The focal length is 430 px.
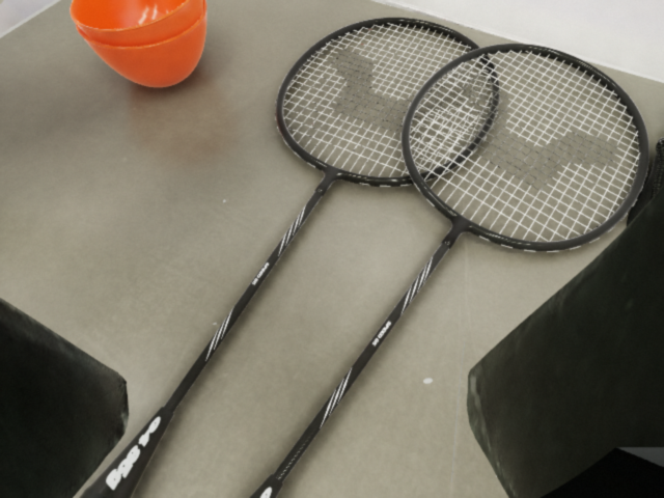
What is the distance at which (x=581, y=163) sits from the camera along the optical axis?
0.363 meters

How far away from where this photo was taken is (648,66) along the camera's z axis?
0.459 metres

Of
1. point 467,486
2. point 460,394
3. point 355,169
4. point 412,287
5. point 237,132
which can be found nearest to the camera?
point 467,486

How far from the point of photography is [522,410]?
7.5cm

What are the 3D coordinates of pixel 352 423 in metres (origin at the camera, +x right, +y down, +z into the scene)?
(0.012, 0.106, 0.260)

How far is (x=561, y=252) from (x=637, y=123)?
16.8 cm

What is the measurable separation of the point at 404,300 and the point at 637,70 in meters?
0.408

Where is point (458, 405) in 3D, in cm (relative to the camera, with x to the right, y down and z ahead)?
(7.9, 9.7, 26.6)

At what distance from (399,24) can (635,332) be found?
0.509m

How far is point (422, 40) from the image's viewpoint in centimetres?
47.4

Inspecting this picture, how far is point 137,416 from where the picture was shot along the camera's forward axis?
0.262m

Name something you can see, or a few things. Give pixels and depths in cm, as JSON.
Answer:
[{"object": "orange bowl", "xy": [188, 50], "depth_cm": 38.7}]

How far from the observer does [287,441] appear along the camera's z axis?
255mm

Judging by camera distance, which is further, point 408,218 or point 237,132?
point 237,132

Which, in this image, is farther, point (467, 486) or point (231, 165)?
point (231, 165)

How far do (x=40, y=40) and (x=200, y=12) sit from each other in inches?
8.66

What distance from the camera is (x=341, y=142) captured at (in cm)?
38.9

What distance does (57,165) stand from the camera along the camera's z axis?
37.2 centimetres
